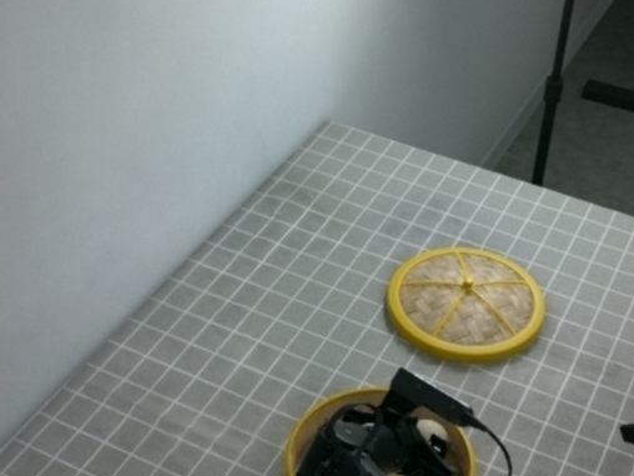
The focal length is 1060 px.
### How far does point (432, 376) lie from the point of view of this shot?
approximately 5 ft

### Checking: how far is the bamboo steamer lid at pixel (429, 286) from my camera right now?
approximately 5 ft

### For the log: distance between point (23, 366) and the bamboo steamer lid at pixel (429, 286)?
approximately 2 ft

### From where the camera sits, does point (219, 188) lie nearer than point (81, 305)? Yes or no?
no

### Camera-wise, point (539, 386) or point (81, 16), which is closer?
point (81, 16)

